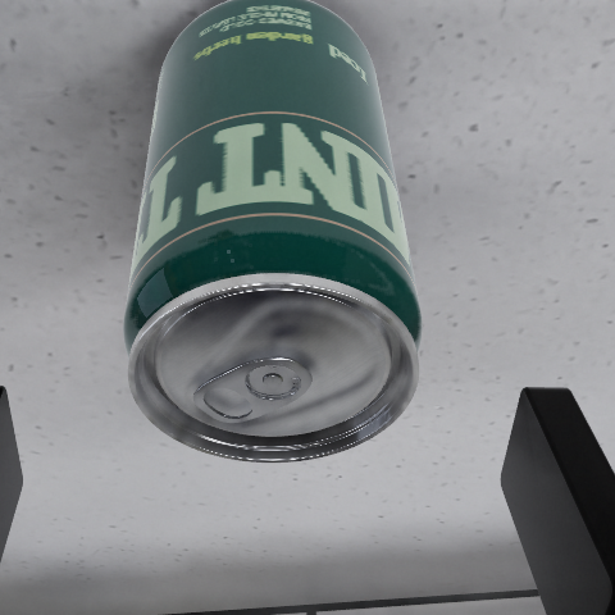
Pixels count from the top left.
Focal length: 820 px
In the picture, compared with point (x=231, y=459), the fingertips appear higher.
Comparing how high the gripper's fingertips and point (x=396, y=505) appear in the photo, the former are higher.
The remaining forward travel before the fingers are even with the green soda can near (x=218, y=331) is 1 centimeter.
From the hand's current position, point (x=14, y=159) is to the left.
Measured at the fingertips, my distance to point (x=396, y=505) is 27 centimeters.
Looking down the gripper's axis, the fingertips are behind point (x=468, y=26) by 11 centimeters.
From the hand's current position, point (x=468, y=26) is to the right.
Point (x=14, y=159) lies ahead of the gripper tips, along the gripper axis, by 12 centimeters.
